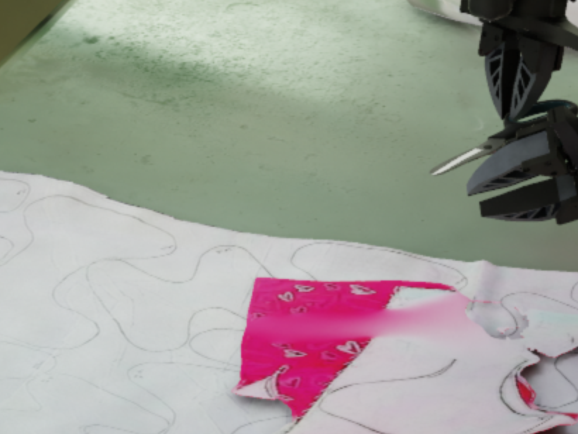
depth of the spot at (131,410) - 2.08 meters
the spot at (51,393) observed depth - 2.10 meters
camera depth of the spot at (230,255) - 2.35 meters
